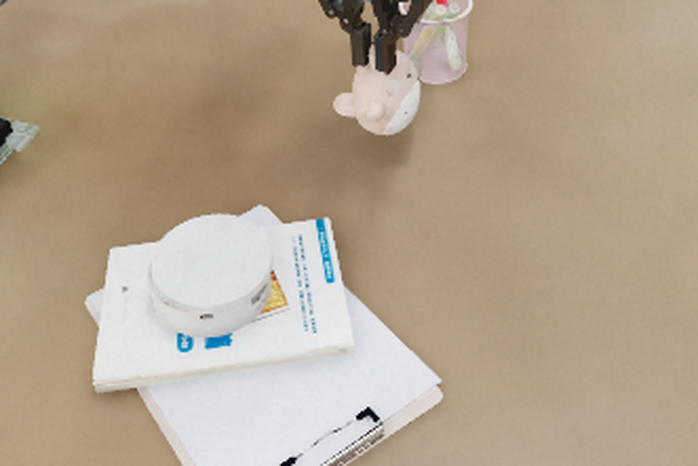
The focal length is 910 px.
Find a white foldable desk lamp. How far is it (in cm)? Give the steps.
Pixel: (235, 285)
Opposite edges: (147, 276), (269, 276)
Size in pixels = 269 - 147 = 122 px
Actual size ≈ 11.6 cm
Depth = focal length × actual size / size in pixels = 910 × 11.6 / 122 = 86.5 cm
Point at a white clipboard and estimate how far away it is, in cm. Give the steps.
Pixel: (363, 393)
Opposite edges: (183, 465), (396, 336)
Size in pixels = √((396 - 183)² + (465 - 336)²) = 249 px
Actual size ≈ 22.3 cm
Depth = focal length × actual size / size in pixels = 910 × 22.3 / 249 = 81.5 cm
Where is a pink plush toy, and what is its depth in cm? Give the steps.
Pixel: (372, 108)
Opposite edges: (364, 126), (404, 54)
Size in pixels = √((404 - 364)² + (126 - 54)²) = 82 px
Actual size ≈ 8.9 cm
Depth = focal length × actual size / size in pixels = 910 × 8.9 / 82 = 98.8 cm
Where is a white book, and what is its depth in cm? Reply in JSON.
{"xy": [285, 321], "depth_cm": 85.4}
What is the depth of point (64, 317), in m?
0.916
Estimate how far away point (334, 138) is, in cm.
108.8
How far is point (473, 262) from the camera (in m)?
0.912
